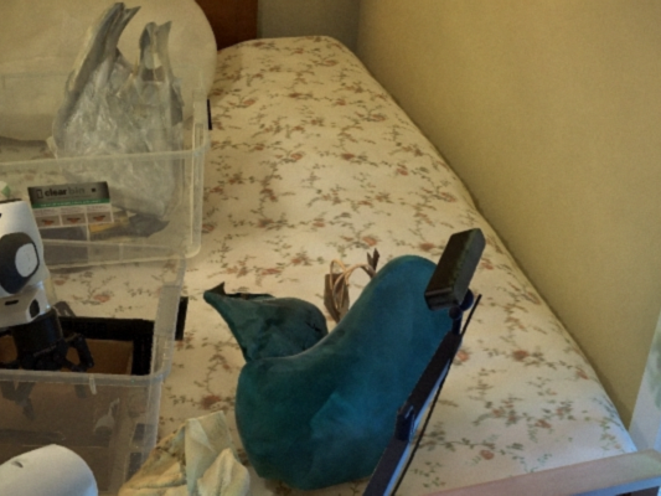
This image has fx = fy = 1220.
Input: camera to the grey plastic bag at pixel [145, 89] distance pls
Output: 249 cm
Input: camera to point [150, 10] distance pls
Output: 303 cm
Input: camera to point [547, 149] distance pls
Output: 259 cm
